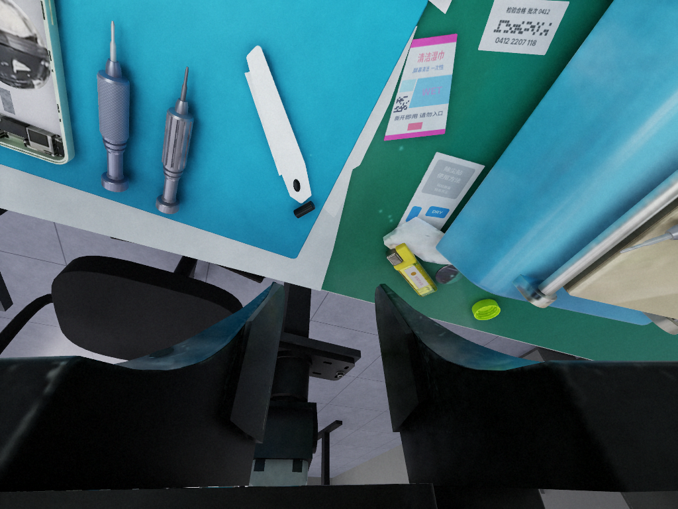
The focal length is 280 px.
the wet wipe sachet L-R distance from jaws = 6.2 centimeters right.
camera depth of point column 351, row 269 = 31.4 centimeters.
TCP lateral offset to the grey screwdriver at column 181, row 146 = 10.5 centimeters left.
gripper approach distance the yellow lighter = 9.4 centimeters.
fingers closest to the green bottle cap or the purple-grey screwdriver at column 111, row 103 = The purple-grey screwdriver.
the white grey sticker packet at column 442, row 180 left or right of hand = Right.
